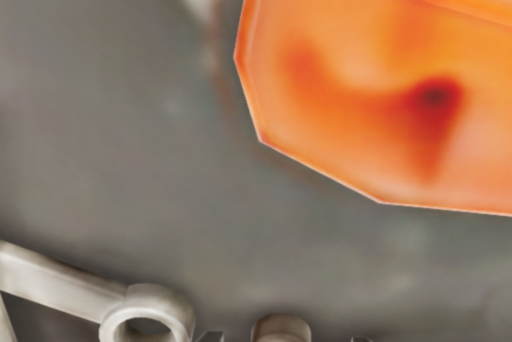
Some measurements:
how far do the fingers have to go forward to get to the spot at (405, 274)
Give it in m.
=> 0.013 metres
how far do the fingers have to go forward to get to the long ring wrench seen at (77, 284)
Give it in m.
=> 0.007 metres
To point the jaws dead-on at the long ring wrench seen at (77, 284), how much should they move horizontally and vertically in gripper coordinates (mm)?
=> 37 millimetres left, 11 millimetres up
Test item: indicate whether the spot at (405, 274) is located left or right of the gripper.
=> right
